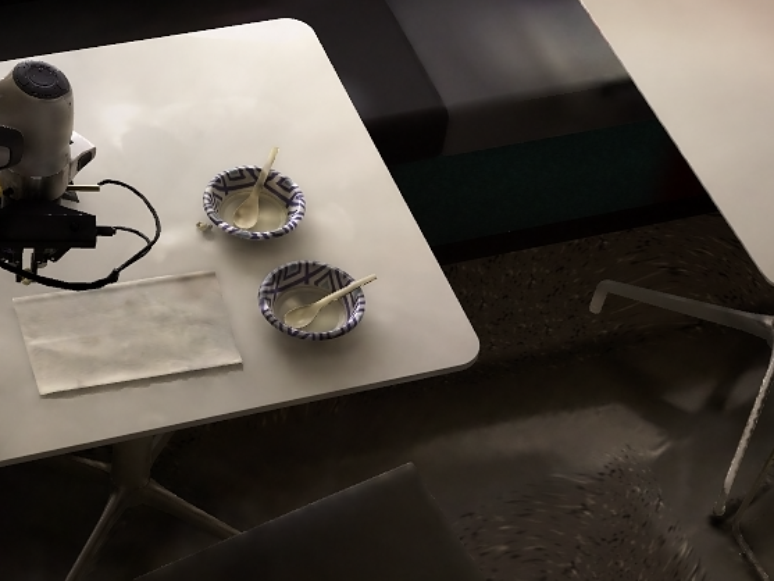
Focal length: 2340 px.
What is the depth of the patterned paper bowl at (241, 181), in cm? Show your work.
Physical span ≈ 15.0 cm
Opposite edges: (202, 202), (305, 202)
Span in pixels = 305 - 202 = 103 px
Distance from the camera = focal length * physical span / span in pixels = 2340 * 15.0 / 103 = 340.8 cm
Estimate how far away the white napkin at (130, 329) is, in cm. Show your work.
Physical span ≈ 28.6 cm
Opposite edges: (26, 346), (227, 314)
Span in pixels = sqrt((227 - 26)^2 + (346 - 314)^2) = 204 px
Distance from the camera = focal length * physical span / span in pixels = 2340 * 28.6 / 204 = 328.1 cm
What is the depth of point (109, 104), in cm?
357.1
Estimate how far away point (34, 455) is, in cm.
307.4
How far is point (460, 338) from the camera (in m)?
3.307
